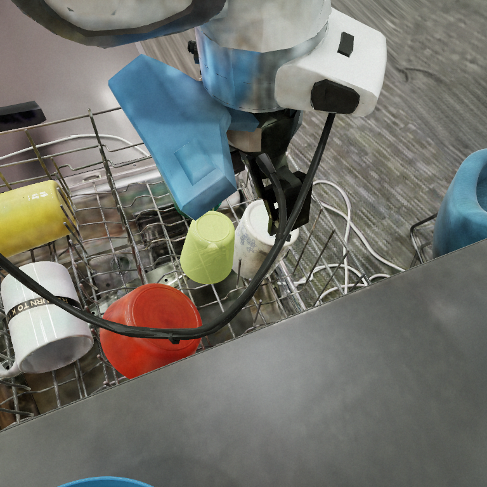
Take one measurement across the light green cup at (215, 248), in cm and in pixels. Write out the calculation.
Real size ≈ 6.7 cm
Opposite edges: (185, 241), (233, 253)
Size in the image = √((233 - 185)² + (253 - 241)²) = 49 px
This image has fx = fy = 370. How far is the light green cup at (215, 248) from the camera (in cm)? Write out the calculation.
Distance from the camera = focal length × real size / size in the image = 370 × 6.7 / 49 = 50.6 cm
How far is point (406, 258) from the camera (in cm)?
132.6
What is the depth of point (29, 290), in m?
0.45
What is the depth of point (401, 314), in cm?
27.7
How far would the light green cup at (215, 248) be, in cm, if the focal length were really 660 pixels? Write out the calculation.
Distance from the camera = focal length × real size / size in the image = 660 × 6.7 / 49 = 90.2 cm
